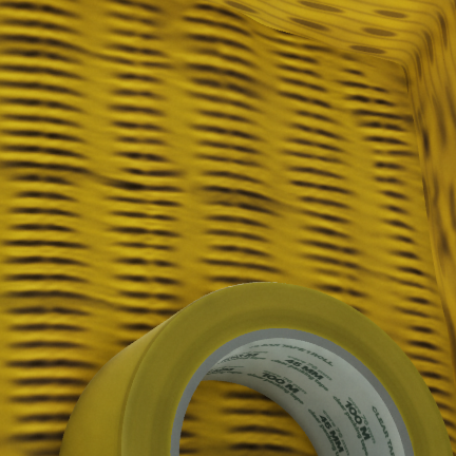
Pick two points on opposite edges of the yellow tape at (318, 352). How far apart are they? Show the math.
Real size ≈ 9.7 cm
Edges: (100, 368), (416, 368)
Size in the image = 416 - 100 = 316 px
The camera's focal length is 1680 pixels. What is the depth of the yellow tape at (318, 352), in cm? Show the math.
Distance from the camera = focal length × real size / size in the image = 1680 × 9.7 / 316 = 51.6 cm
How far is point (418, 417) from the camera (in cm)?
51.0
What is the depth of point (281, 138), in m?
0.583
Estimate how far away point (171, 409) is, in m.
0.467
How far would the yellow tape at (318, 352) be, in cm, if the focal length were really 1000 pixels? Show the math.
Distance from the camera = focal length × real size / size in the image = 1000 × 9.7 / 316 = 30.7 cm
